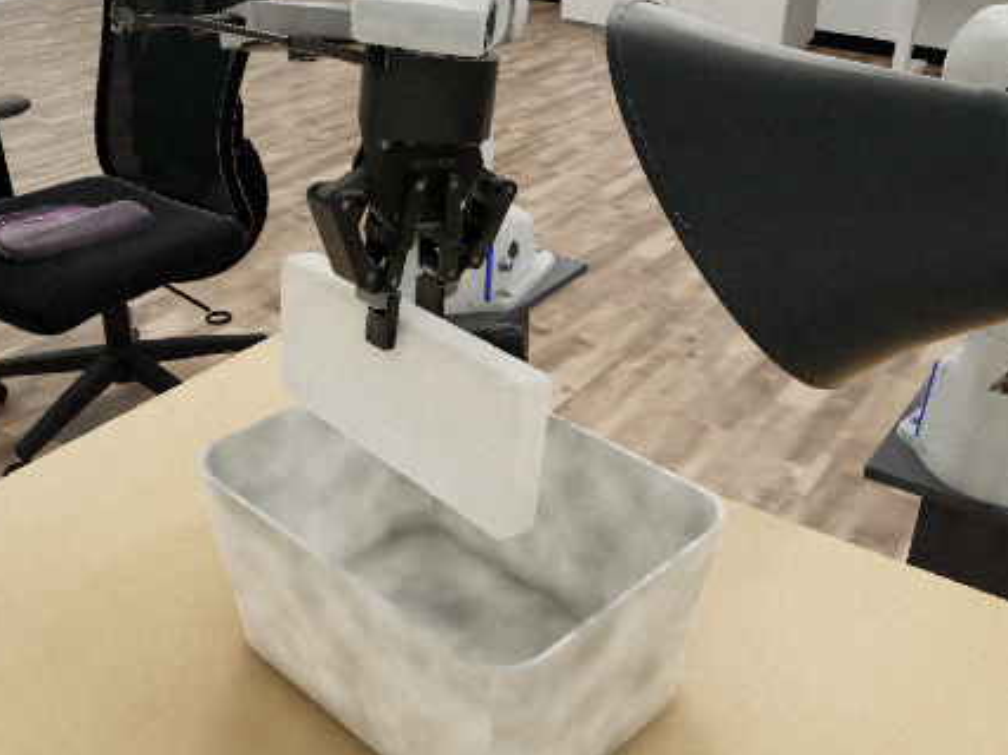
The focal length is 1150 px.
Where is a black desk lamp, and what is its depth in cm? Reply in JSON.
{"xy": [815, 206], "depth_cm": 33.9}
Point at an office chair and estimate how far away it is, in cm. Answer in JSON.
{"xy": [192, 189], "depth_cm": 248.0}
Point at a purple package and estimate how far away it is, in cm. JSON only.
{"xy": [31, 239], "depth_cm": 217.0}
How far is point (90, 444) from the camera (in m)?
1.04
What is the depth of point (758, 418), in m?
2.59
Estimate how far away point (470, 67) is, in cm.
60.6
